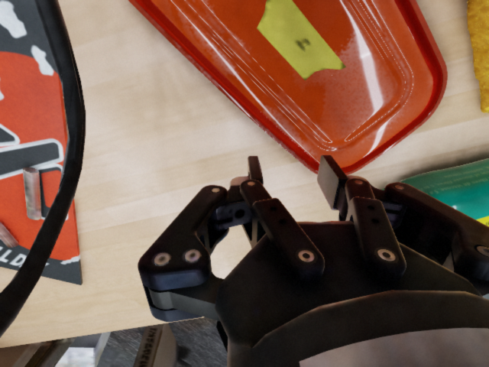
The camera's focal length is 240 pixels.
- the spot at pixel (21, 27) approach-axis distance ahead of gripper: 3.2 centimeters.
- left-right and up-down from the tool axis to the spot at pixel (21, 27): 17.5 centimeters left / 8.6 centimeters up.
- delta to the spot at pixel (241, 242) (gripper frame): 3.4 centimeters left / 12.1 centimeters down / 5.2 centimeters forward.
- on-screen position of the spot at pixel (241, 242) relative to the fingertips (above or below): Below.
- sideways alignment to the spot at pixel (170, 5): 7.5 centimeters left.
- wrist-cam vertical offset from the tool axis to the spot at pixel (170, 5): 9.6 centimeters up.
